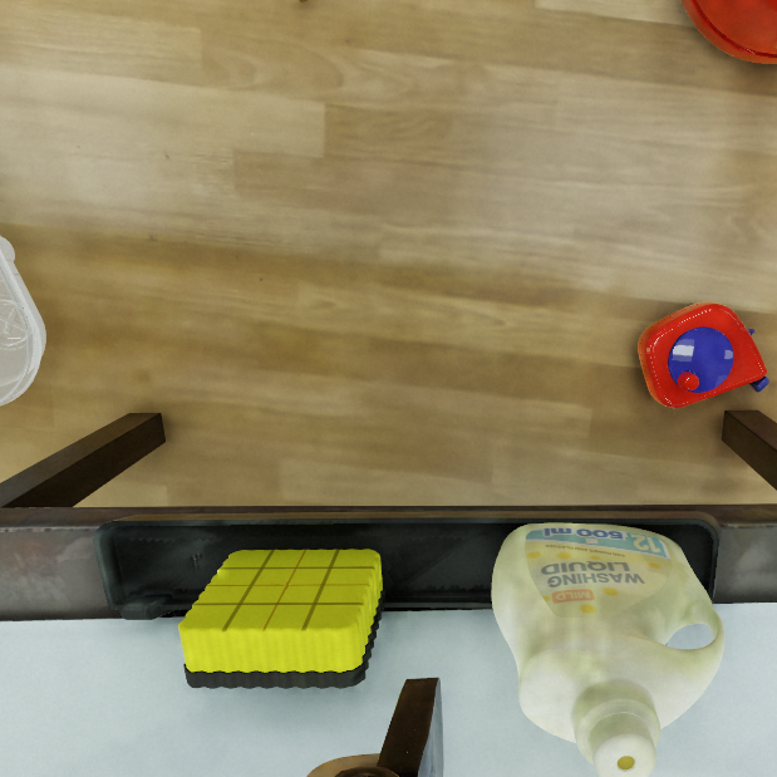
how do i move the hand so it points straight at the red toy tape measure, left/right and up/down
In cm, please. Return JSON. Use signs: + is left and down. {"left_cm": -8.3, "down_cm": -7.7}
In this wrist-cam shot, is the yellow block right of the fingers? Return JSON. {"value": false}
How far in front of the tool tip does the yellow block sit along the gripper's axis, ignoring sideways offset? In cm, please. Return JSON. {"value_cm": 5.5}
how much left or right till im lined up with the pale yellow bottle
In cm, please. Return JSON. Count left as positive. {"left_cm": 0.2}
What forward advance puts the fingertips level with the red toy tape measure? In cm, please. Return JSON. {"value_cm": 24.6}
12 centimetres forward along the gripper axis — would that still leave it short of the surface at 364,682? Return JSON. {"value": false}
